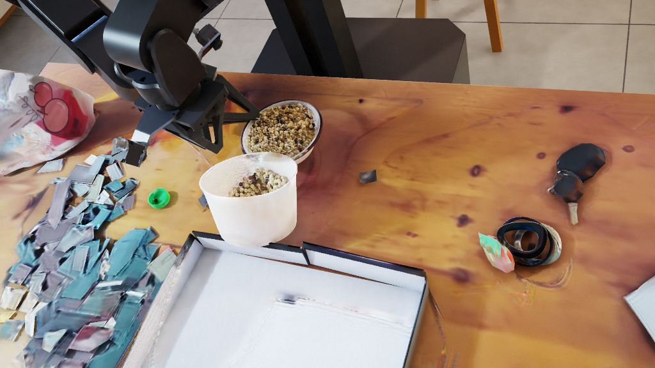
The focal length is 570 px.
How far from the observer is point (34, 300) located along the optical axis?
778 millimetres

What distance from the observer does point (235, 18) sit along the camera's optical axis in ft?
7.55

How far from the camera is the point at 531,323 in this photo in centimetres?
59.4

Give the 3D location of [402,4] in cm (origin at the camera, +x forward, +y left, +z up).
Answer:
(208.0, -27.4, 65.7)

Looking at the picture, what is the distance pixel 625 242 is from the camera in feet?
2.02

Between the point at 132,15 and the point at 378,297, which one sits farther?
the point at 378,297

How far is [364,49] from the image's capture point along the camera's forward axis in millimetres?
1632

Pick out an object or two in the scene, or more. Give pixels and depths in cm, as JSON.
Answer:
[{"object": "white cup", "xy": [233, 226], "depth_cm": 67.6}]

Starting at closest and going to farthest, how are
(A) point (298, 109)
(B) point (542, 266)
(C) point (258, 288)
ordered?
1. (B) point (542, 266)
2. (C) point (258, 288)
3. (A) point (298, 109)

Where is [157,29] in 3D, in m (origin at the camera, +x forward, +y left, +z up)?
(0.580, 0.173, 0.158)

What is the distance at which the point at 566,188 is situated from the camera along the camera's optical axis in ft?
2.15

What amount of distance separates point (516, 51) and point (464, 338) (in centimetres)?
141.4

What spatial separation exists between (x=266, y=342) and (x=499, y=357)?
0.26 metres

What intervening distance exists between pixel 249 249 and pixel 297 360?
15.5 centimetres

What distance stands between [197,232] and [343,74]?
0.80 m

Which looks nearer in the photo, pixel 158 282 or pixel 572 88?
pixel 158 282

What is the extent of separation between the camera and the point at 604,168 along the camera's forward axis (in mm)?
670

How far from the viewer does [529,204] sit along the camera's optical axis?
67.1cm
